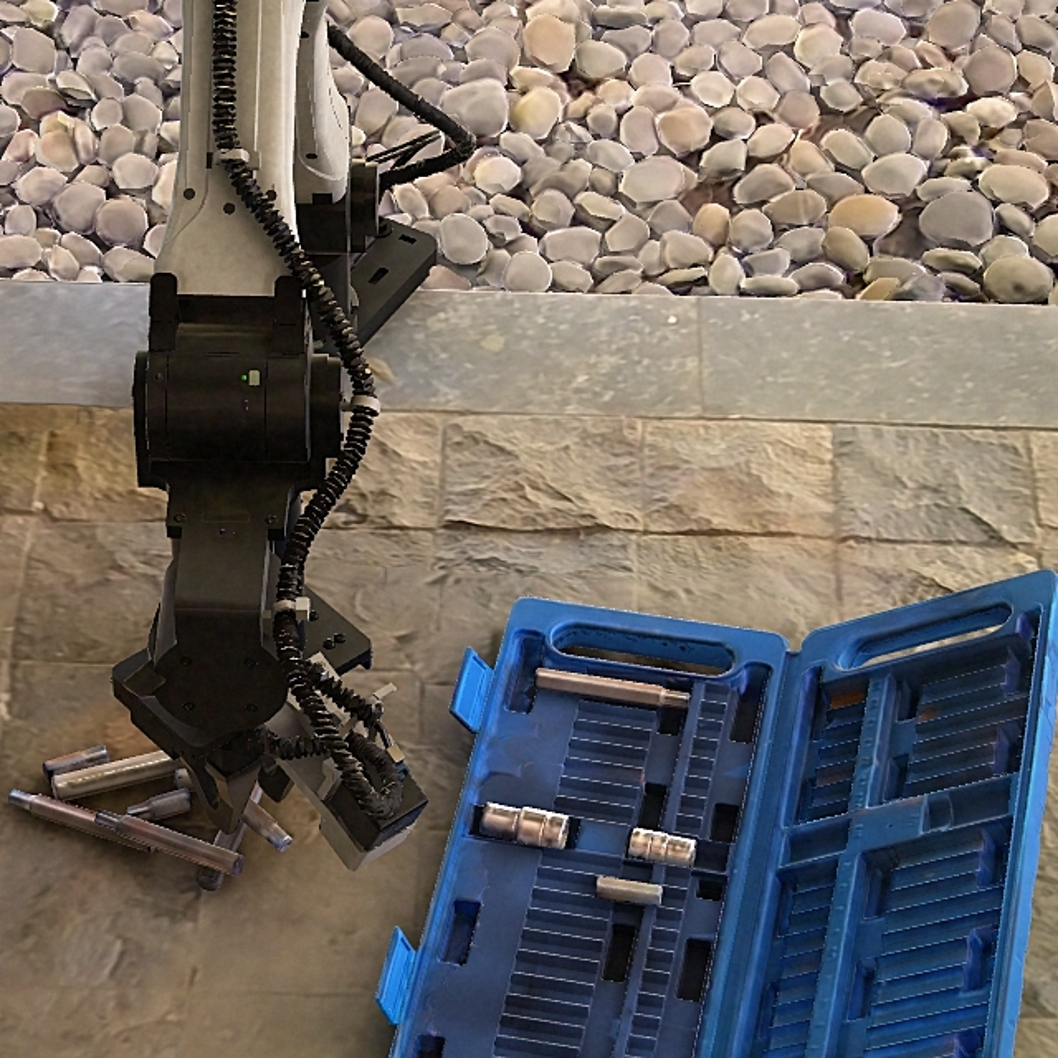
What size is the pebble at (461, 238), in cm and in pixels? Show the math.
Real size: about 2.8 cm
Edges: (439, 238), (487, 238)
Size in the image = 487 - 439 = 48 px
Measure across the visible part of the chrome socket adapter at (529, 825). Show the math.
Real size: about 4.1 cm
Edges: (481, 818), (568, 831)
Size in the image = sqrt((568 - 481)^2 + (831 - 818)^2) = 88 px
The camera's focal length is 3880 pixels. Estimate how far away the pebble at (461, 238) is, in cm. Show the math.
Distance = focal length * real size / size in the image = 3880 * 2.8 / 48 = 226.3 cm
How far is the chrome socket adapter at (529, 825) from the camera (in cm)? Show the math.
Distance = focal length * real size / size in the image = 3880 * 4.1 / 88 = 180.8 cm
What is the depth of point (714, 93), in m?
2.42
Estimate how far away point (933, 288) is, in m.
2.26
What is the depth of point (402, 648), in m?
1.90
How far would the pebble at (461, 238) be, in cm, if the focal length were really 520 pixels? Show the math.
Distance = focal length * real size / size in the image = 520 * 2.8 / 48 = 30.3 cm
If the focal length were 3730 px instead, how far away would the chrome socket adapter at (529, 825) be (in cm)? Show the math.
Distance = focal length * real size / size in the image = 3730 * 4.1 / 88 = 173.8 cm
